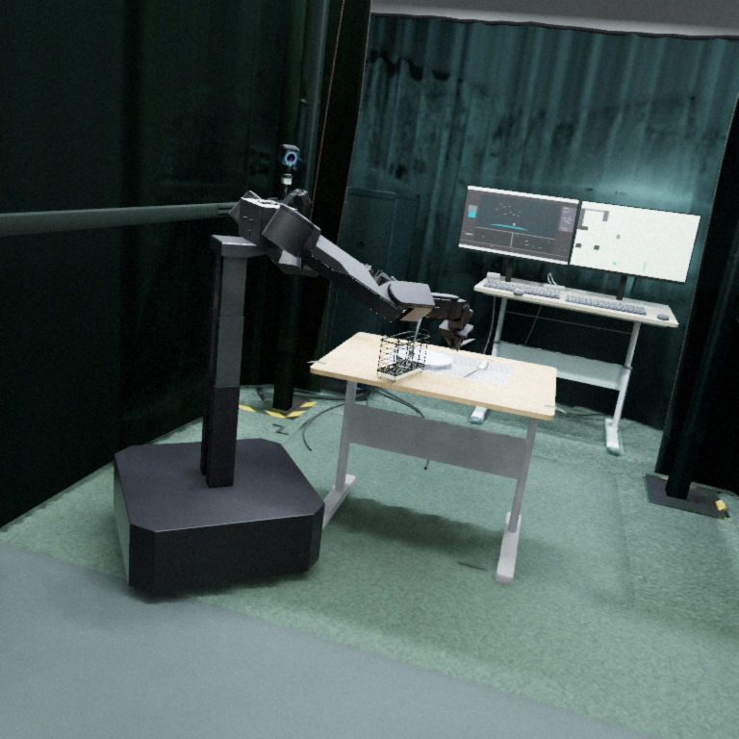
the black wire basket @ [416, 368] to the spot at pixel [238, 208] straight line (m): 0.79
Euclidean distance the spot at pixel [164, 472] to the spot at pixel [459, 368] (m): 1.08
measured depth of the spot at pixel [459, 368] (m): 2.49
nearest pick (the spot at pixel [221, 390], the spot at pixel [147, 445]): spot at pixel [221, 390]
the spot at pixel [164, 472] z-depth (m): 2.32
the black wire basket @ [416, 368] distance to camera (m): 2.32
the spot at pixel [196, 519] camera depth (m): 2.06
